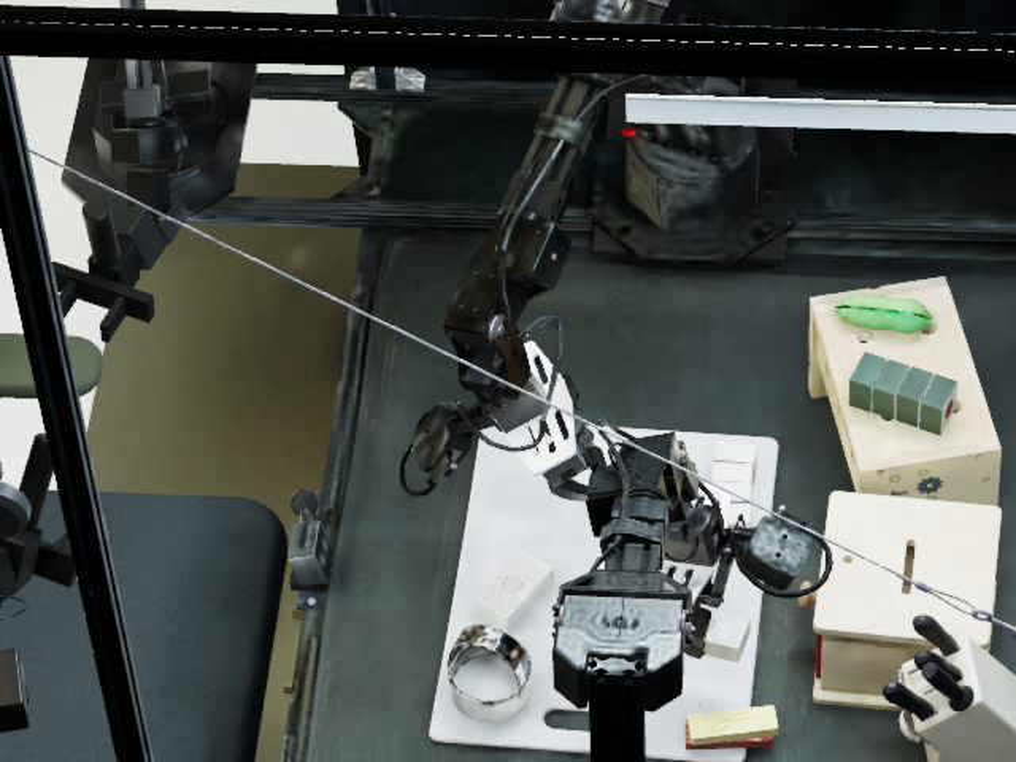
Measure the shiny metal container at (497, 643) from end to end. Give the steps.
Real size ≈ 8.9 cm
Edges: (490, 625), (490, 723)
Apparent size = 723 - 625 = 98 px
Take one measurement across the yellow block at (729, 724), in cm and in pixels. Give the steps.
Real size ≈ 7.6 cm
Edges: (689, 730), (776, 719)
Apparent size = sqrt((776 - 689)^2 + (730 - 719)^2) = 88 px
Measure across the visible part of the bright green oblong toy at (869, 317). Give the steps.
Real size ≈ 8.6 cm
Edges: (835, 313), (930, 326)
Apparent size = sqrt((930 - 835)^2 + (326 - 313)^2) = 96 px
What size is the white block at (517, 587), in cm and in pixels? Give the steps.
Real size ≈ 7.4 cm
Edges: (487, 621), (542, 560)
Apparent size = sqrt((542 - 487)^2 + (621 - 560)^2) = 82 px
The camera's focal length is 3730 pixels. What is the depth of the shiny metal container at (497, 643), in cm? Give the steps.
Depth = focal length * real size / apparent size = 3730 * 8.9 / 98 = 338.7 cm
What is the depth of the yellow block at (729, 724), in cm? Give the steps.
Depth = focal length * real size / apparent size = 3730 * 7.6 / 88 = 322.1 cm
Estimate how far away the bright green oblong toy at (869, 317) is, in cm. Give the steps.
Depth = focal length * real size / apparent size = 3730 * 8.6 / 96 = 334.1 cm
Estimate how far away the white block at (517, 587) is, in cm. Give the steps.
Depth = focal length * real size / apparent size = 3730 * 7.4 / 82 = 336.6 cm
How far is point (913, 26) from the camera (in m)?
3.631
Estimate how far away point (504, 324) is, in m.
3.141
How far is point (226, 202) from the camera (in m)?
3.637
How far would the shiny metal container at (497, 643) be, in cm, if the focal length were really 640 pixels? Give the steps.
Depth = focal length * real size / apparent size = 640 * 8.9 / 98 = 58.1 cm
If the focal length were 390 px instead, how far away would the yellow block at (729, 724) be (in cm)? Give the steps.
Depth = focal length * real size / apparent size = 390 * 7.6 / 88 = 33.7 cm
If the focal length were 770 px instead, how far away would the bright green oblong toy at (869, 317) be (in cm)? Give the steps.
Depth = focal length * real size / apparent size = 770 * 8.6 / 96 = 69.0 cm
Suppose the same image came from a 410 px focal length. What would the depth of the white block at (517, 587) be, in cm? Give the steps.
Depth = focal length * real size / apparent size = 410 * 7.4 / 82 = 37.0 cm
